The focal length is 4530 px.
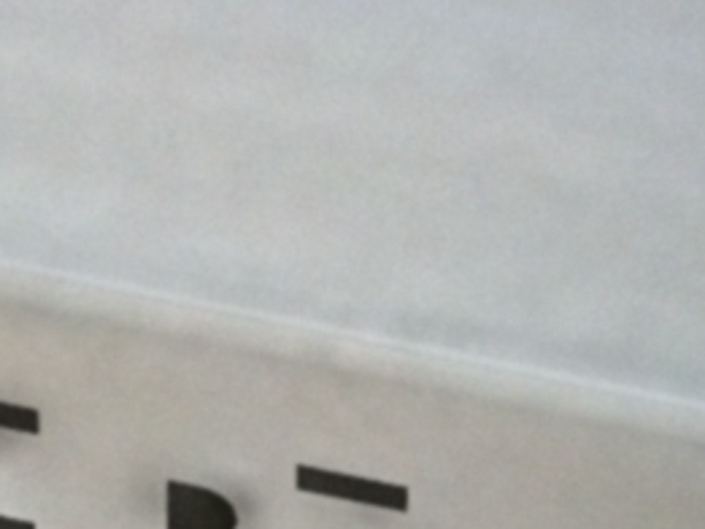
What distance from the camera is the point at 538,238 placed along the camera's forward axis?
34.8 cm

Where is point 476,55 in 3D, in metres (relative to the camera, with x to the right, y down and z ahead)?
(0.010, -0.017, 0.364)

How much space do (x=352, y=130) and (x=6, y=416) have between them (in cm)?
3.5

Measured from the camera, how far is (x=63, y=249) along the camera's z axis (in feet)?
1.134

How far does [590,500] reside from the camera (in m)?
0.343

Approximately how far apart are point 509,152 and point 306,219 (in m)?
0.018

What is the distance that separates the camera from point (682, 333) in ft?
1.117

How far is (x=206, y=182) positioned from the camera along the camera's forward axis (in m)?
0.352

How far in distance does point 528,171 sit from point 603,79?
0.042 feet

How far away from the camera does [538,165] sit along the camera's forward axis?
35.4 centimetres

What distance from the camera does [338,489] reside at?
13.75 inches

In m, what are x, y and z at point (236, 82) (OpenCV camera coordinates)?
(-0.009, -0.015, 0.361)

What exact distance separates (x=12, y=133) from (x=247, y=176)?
0.063ft

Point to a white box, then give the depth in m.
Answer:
[341, 344], 0.341 m

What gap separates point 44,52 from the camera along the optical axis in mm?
363
